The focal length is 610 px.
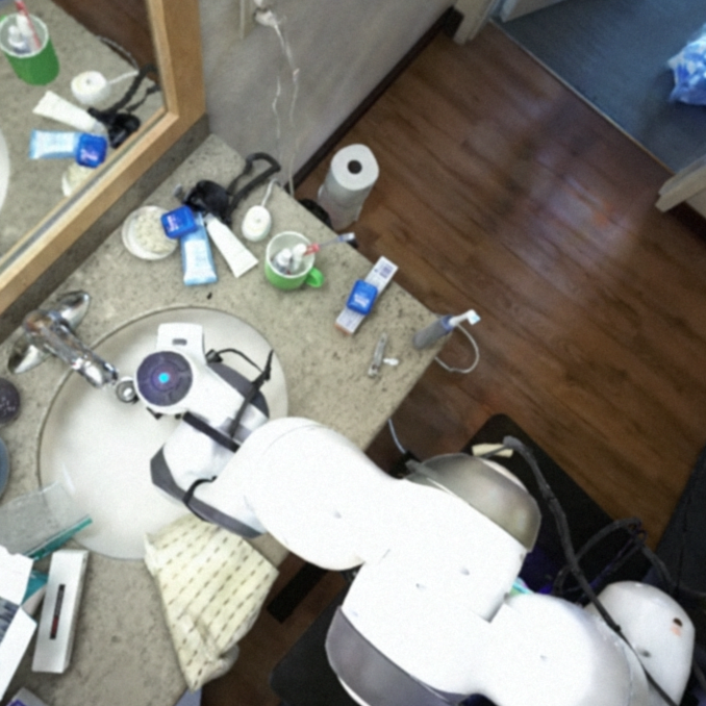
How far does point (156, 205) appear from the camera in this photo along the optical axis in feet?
3.32

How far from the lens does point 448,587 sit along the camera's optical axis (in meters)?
0.46

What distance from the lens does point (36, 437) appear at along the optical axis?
91.6 centimetres

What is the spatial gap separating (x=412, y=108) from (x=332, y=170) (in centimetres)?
65.0

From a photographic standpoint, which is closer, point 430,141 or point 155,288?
point 155,288

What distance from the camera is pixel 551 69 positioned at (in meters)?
2.26

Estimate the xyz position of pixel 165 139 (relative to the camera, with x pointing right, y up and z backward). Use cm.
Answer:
(-28.8, 32.8, -91.6)

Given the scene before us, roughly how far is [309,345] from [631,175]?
1.76 metres

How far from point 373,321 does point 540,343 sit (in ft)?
3.82

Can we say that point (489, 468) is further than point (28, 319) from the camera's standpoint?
No

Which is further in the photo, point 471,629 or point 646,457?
point 646,457

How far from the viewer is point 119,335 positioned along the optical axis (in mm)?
1052

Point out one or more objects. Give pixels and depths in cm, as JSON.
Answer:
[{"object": "patterned cloth", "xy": [230, 591], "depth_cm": 92.0}, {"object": "small white box", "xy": [72, 575], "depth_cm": 85.7}]

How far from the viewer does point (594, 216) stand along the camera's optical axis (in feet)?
7.16

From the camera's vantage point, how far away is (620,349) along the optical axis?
2110 mm

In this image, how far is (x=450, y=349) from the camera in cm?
198.7

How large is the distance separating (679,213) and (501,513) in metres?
2.12

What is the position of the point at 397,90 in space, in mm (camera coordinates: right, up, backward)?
(155, 924, -2115)
